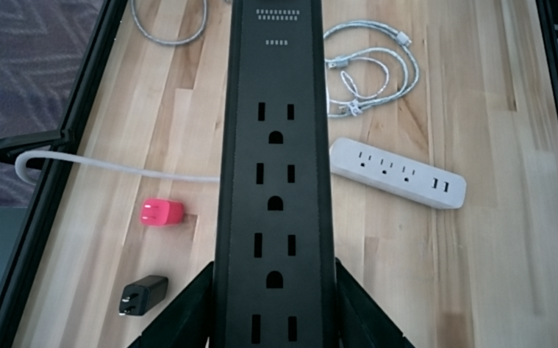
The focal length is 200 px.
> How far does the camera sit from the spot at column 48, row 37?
64.9 centimeters
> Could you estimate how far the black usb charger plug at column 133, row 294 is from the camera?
21.4 centimeters
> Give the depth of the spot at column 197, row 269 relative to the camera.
25.7 centimeters
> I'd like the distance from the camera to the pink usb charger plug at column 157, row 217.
23.4 centimeters
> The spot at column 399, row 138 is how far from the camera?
29.5 centimeters
